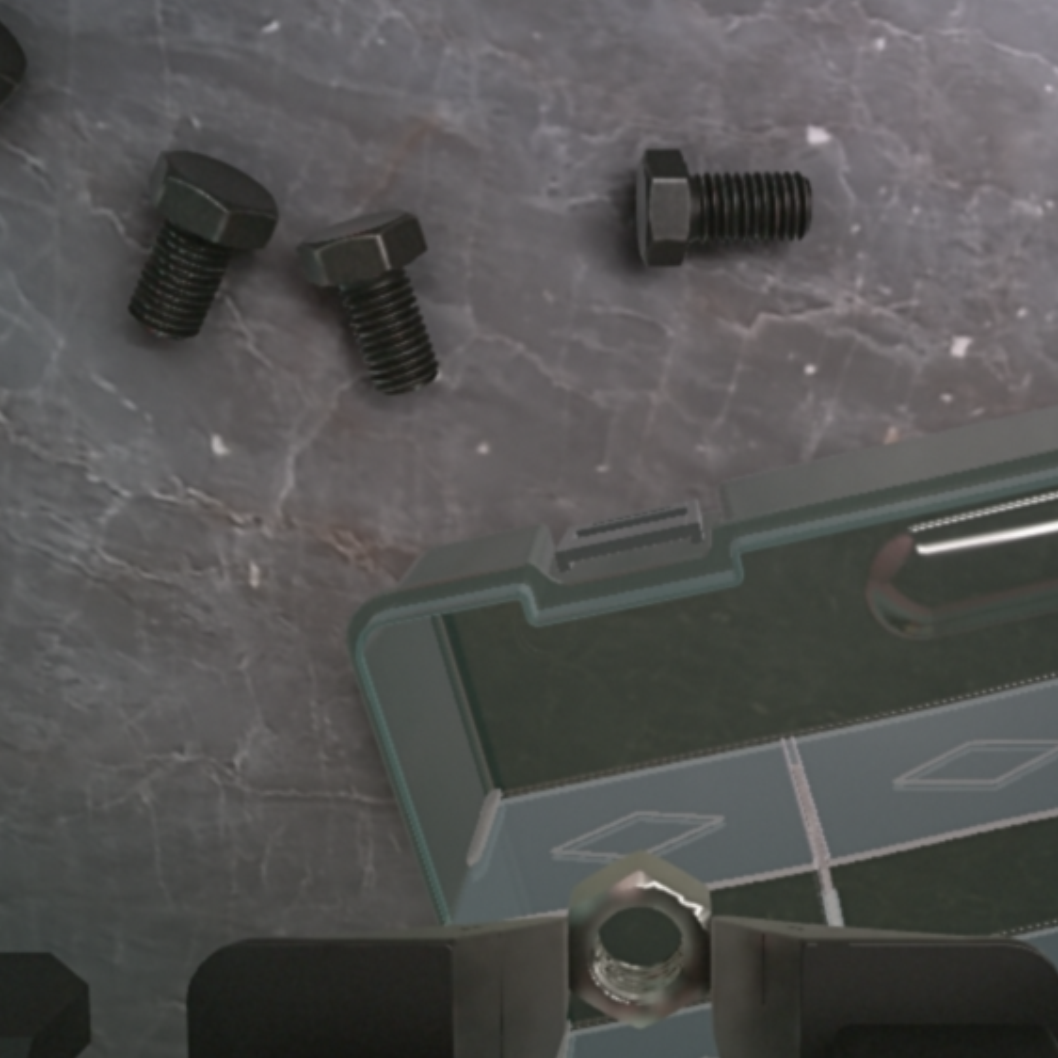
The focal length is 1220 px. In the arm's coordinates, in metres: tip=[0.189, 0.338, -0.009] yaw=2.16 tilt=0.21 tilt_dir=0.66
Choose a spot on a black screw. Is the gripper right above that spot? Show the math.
Black screw: at (183, 281)
Going straight down, the gripper lands at: (651, 732)
Offset right in the picture: about -0.090 m
Offset up in the picture: about 0.103 m
Picture right, in the arm's axes = (cos(yaw), sin(yaw)) = (cos(2.16), sin(2.16)) = (-0.556, 0.831)
Picture up, in the arm's axes = (-sin(yaw), cos(yaw)) = (-0.831, -0.556)
Move = offset right * picture right + offset up * picture up = -0.090 * (-0.556, 0.831) + 0.103 * (-0.831, -0.556) = (-0.036, -0.132) m
Goal = tip + move = (0.189, 0.338) + (-0.036, -0.132) = (0.153, 0.206) m
Distance to move = sqrt((-0.036)^2 + (-0.132)^2) = 0.137 m
Lined up (within 0.02 m)? 0.137 >= 0.02, so no
